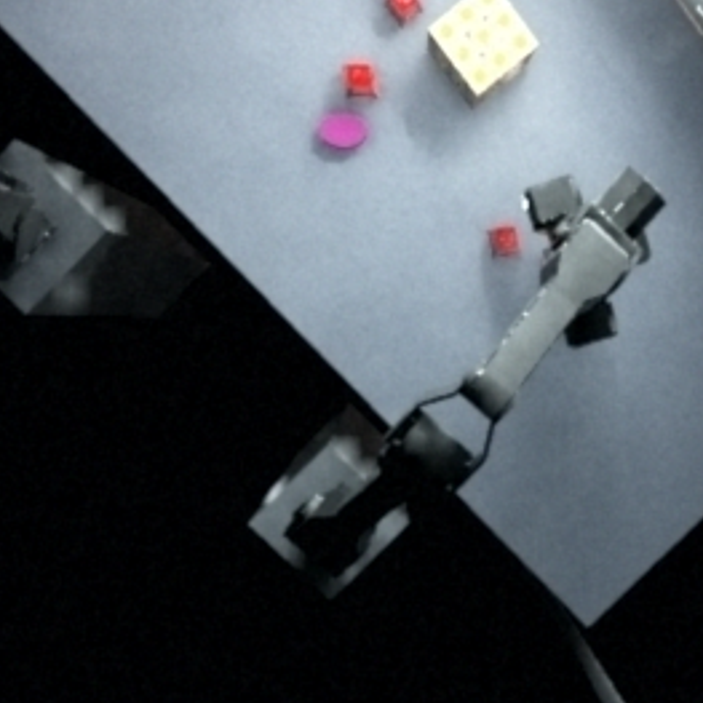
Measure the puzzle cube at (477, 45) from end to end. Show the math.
True size ~ 10.8 cm
Edge pixels: (444, 74), (515, 14)
Size in the image = sqrt((515 - 444)**2 + (74 - 14)**2) = 93 px
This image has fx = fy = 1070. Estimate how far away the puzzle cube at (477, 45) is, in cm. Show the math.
Distance = focal length * true size / size in the image = 1070 * 10.8 / 93 = 124.3 cm
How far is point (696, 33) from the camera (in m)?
1.273
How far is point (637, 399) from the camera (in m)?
1.344
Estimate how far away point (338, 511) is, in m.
1.146
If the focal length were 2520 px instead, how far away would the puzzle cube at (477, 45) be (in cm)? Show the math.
Distance = focal length * true size / size in the image = 2520 * 10.8 / 93 = 292.6 cm
